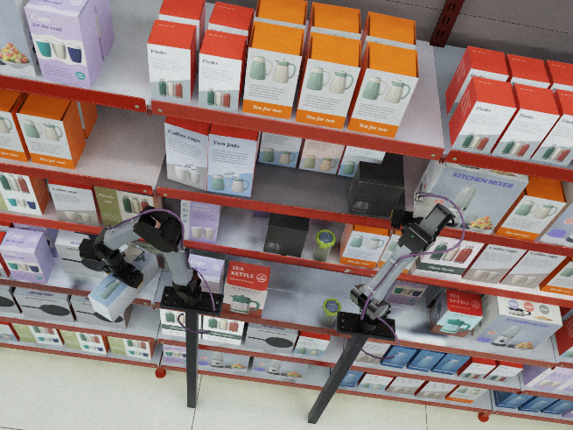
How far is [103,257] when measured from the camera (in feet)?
5.784

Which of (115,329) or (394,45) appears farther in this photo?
(115,329)

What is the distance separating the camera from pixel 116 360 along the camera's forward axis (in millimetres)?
2777

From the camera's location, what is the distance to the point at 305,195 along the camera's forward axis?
6.250 ft

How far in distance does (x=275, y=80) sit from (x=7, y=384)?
7.239 ft

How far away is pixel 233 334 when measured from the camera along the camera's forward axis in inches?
98.16

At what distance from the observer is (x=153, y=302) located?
231.0cm

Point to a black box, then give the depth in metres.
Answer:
(366, 198), 1.824 metres

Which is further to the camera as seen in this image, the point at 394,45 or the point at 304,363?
the point at 304,363

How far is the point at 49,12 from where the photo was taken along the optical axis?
137.4 centimetres

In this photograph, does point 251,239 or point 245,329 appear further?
point 245,329

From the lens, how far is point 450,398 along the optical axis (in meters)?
2.872

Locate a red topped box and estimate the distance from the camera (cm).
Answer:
[454,320], 228.3 cm

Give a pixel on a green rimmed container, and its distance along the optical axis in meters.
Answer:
(325,244), 2.022 meters

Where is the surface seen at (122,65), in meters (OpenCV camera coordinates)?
(-0.477, -0.436, 1.630)

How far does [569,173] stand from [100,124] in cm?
153.1

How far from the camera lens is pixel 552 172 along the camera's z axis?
63.47 inches

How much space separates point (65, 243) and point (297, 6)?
4.181 feet

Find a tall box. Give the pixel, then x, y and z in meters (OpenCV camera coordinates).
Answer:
(194, 167), at (-0.293, -0.151, 1.781)

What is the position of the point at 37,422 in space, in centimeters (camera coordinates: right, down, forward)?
(-119.4, 99.3, 267.2)

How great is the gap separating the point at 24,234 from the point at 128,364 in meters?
1.043
